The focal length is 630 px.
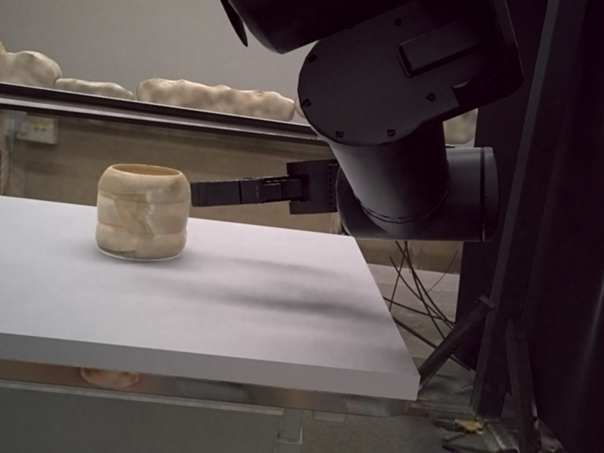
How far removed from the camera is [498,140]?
1.85 m

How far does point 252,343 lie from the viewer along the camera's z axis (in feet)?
1.73

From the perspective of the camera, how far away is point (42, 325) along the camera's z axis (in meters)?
0.51

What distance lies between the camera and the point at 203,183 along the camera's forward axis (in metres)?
0.65

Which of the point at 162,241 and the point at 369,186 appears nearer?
the point at 369,186

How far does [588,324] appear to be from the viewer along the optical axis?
1633mm

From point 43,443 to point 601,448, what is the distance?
1.26 metres

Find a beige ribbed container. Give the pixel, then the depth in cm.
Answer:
[142, 223], 70.5 cm

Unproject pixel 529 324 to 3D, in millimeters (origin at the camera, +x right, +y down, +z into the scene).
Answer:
(654, 282, 1822)

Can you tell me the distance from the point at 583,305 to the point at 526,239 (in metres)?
0.23

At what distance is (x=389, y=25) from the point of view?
36.4 cm

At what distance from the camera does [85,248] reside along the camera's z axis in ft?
2.42

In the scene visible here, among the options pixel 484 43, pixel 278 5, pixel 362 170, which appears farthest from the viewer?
pixel 362 170

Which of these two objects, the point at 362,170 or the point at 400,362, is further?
the point at 400,362

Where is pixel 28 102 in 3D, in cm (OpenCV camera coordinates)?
(-99.9, -45.2, 229.4)

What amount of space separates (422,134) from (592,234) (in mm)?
1461

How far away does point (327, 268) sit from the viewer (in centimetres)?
78.8

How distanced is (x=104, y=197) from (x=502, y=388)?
137.8cm
